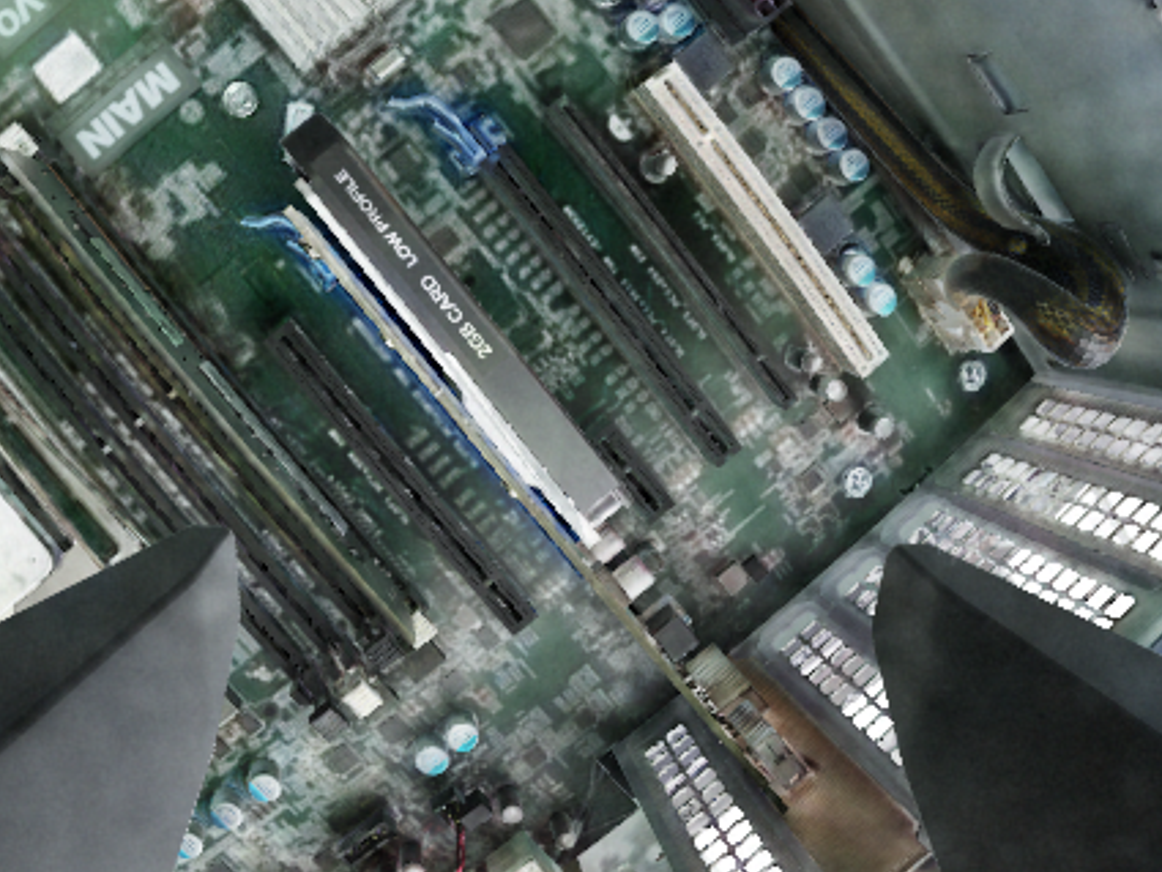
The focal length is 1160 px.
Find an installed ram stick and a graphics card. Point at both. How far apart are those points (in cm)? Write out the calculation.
Installed ram stick: at (69, 214), depth ≈ 23.4 cm
Graphics card: at (556, 452), depth ≈ 19.8 cm
Offset across the image ≈ 10.9 cm
Depth offset = 23.4 - 19.8 = 3.6 cm
Distance = sqrt(offset across the image^2 + depth offset^2) = sqrt(10.9^2 + 3.6^2) = 11.5 cm
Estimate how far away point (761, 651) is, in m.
0.270
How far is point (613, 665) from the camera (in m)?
0.275
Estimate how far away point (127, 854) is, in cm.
7.7
